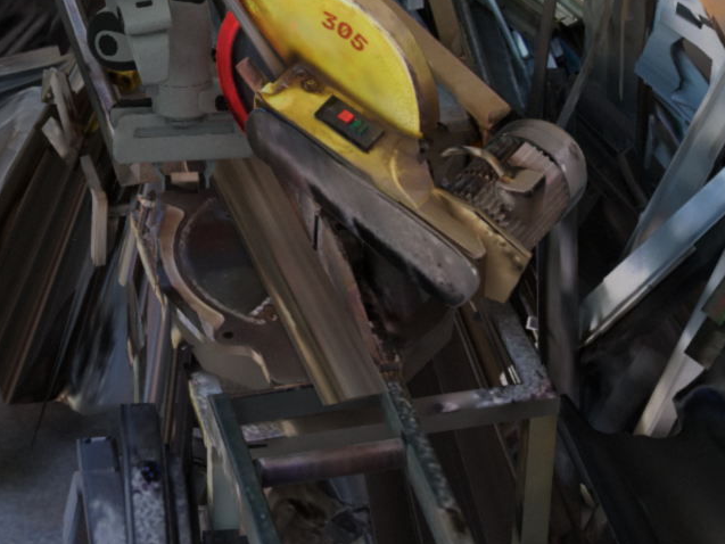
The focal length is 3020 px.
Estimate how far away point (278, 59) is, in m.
4.080
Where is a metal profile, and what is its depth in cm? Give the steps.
Pixel: (265, 204)
Edge pixels: (267, 293), (323, 265)
Span in the image = √((323 - 267)² + (293 - 265)²) = 63 px
Actual span ≈ 8.5 cm
Depth = focal length × actual span / span in the image = 3020 × 8.5 / 63 = 407.5 cm
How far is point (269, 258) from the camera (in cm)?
417.4
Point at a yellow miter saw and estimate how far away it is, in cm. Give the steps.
Pixel: (283, 66)
Edge pixels: (270, 167), (386, 4)
Span in the image = √((386 - 270)² + (167 - 4)²) = 200 px
Actual span ≈ 26.3 cm
Depth = focal length × actual span / span in the image = 3020 × 26.3 / 200 = 397.1 cm
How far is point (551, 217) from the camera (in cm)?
400.1
